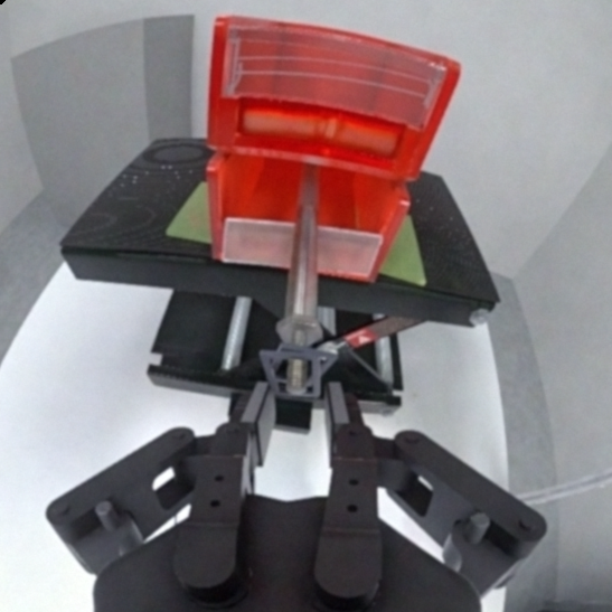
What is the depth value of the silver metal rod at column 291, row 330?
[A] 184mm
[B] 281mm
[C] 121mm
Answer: C
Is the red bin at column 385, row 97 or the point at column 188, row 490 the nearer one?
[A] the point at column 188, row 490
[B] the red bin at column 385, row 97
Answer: A
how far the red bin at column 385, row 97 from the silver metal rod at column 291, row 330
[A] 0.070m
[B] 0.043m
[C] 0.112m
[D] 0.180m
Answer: C
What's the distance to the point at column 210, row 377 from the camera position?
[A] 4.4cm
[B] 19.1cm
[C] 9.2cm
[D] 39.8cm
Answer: D
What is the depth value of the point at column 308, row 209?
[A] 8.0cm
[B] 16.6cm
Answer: B
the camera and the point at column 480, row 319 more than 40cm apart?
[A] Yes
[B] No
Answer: B
